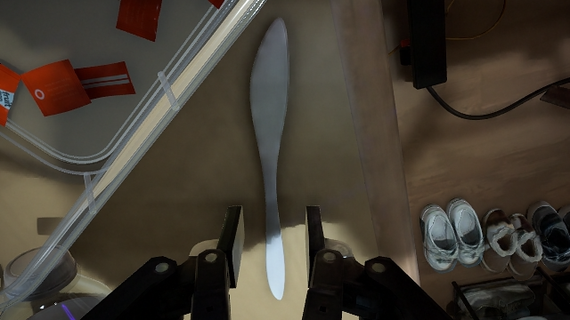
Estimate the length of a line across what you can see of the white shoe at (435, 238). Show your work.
Physical size ≈ 10.3 cm
Edges: (422, 240), (454, 236)
Apparent size = √((454 - 422)² + (240 - 236)²) = 32 px
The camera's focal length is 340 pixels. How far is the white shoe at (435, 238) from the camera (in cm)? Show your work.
Distance = focal length · physical size / apparent size = 340 · 10.3 / 32 = 109.4 cm
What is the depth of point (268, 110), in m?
0.165
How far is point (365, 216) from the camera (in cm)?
19.4
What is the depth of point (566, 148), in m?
1.005
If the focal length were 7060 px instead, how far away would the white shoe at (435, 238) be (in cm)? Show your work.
Distance = focal length · physical size / apparent size = 7060 · 10.3 / 32 = 2272.4 cm
